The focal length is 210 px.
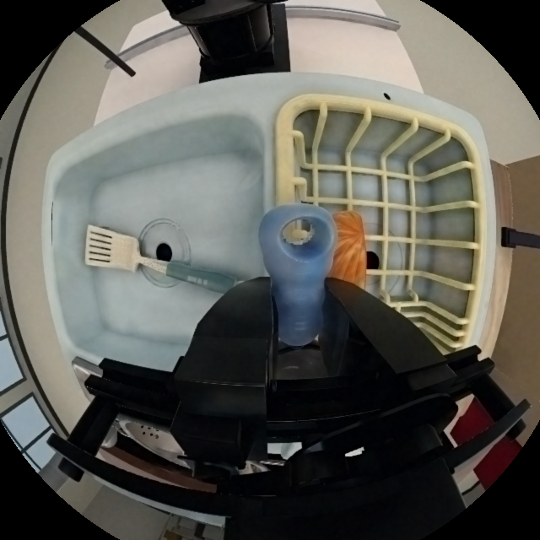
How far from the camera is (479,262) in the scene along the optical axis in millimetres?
85

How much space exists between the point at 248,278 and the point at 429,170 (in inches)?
7.05

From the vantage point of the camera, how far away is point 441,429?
0.87 inches

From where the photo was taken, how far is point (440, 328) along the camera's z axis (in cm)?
12.5

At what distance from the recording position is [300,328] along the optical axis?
0.064 m

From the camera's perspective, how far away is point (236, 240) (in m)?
0.166

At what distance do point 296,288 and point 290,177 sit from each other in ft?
0.185

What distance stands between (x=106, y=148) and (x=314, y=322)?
0.179m

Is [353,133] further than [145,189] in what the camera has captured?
No

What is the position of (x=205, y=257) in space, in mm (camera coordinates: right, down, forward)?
(-53, -10, 171)

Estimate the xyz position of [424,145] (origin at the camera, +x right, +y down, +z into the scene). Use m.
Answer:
(0.110, -0.089, 0.105)

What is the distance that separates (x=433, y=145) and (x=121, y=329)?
0.325 m

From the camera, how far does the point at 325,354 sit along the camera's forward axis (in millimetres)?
61

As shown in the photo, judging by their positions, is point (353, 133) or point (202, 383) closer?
point (202, 383)

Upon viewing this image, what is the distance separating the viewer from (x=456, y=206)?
0.306 feet

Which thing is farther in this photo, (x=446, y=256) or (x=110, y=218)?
(x=110, y=218)

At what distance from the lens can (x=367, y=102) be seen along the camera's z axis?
0.079 m
